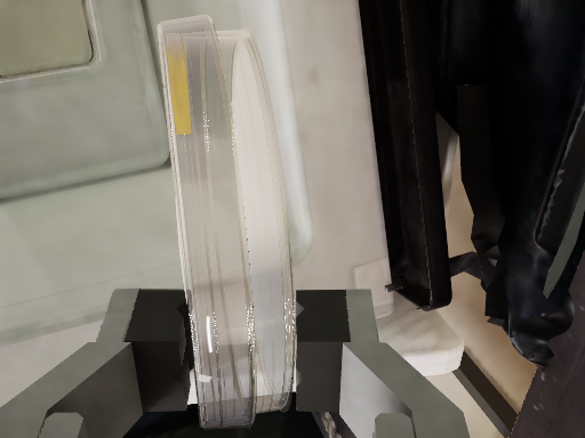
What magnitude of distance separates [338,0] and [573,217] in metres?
0.11

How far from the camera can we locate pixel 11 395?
0.790 ft

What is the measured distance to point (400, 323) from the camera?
339 mm

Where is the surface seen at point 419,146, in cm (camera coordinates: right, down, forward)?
(4.7, -2.7, 25.7)

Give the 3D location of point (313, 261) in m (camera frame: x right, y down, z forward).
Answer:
(0.008, 0.017, 0.270)

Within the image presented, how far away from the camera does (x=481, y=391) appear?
0.65 m

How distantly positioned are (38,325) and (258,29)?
0.13 m

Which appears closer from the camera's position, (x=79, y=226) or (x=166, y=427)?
(x=79, y=226)

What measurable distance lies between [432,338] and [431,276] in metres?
0.07

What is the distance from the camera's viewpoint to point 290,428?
3.966 ft

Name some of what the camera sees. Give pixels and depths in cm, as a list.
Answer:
- petri dish (203, 225): 12.0 cm

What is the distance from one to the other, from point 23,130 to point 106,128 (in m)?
0.06

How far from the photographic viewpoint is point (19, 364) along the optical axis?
0.787ft

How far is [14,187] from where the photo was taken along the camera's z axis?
47.8 cm

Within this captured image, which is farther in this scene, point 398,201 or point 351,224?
point 398,201

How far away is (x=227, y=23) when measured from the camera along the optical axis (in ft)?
0.98

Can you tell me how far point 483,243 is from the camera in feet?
0.98

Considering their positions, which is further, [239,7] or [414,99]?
[239,7]
